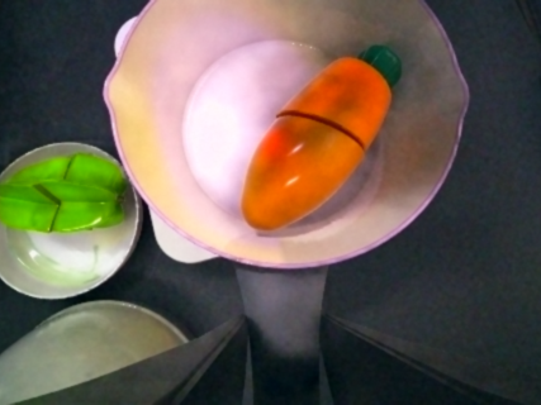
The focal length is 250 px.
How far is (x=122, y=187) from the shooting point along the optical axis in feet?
0.51

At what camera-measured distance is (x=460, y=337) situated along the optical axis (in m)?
0.17

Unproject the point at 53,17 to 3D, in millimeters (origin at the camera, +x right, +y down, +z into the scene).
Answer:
(-166, -142, 188)

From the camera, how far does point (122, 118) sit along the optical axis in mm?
84

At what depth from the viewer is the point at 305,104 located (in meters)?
0.08

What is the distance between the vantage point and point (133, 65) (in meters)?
0.09

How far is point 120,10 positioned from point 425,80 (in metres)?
0.22

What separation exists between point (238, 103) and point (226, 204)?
0.161ft

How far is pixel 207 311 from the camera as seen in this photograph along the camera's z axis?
166mm

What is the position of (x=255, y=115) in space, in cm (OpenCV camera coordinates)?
(-0.7, -4.1, 11.9)

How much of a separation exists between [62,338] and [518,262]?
0.28 m

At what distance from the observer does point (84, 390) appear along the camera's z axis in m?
0.03

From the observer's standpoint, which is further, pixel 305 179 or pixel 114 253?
pixel 114 253

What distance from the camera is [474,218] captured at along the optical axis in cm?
17.8

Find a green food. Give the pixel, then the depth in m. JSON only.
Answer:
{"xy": [88, 195], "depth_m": 0.137}

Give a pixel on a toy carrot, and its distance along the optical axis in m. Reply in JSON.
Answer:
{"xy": [314, 160], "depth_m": 0.080}

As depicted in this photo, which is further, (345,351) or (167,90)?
(167,90)

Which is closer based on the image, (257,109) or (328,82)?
(328,82)

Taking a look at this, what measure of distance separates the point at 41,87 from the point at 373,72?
22.9 centimetres
